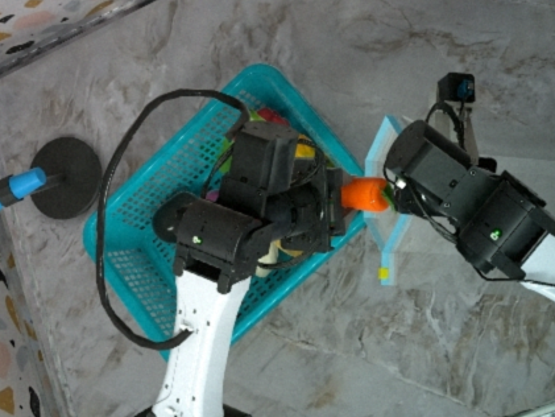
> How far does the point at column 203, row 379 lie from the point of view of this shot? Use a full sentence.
The distance between the lens and the point at column 203, row 379 is 4.9 feet.
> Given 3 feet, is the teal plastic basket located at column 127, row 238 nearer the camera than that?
no
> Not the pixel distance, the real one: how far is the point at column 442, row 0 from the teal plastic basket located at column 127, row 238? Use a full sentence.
The real-world distance between the point at column 442, row 0 and the teal plastic basket located at column 127, row 238 is approximately 1.7 feet.
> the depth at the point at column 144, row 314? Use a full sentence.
From the viewpoint of this photo, the point at column 144, row 314 is 6.3 feet away.
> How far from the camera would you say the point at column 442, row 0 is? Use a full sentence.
Seen from the camera, the point at column 442, row 0 lies at a depth of 6.3 feet.
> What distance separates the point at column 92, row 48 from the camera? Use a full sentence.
From where the picture was taken, the point at column 92, row 48 is about 6.9 feet away.
